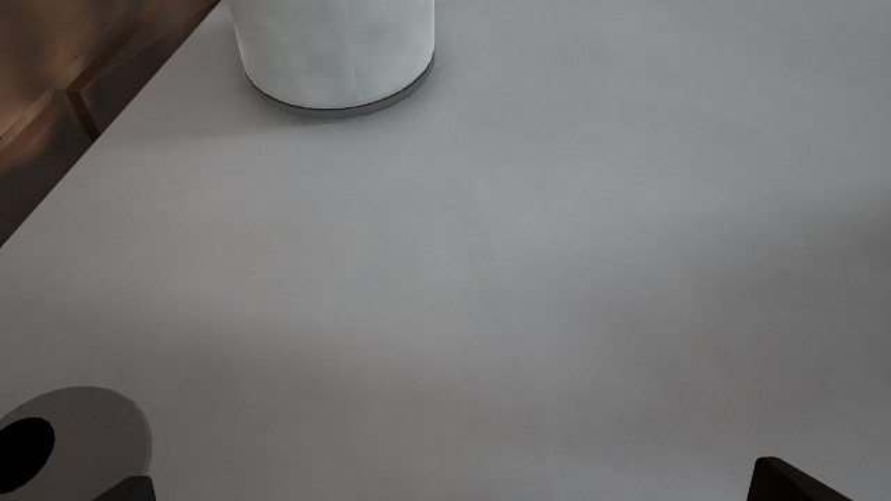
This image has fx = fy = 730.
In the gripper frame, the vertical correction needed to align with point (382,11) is 4.0 centimeters up.
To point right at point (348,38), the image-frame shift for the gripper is up.
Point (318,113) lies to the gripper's left.
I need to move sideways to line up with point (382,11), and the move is 2.7 centimeters to the left.
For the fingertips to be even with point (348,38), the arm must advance 22.4 centimeters.
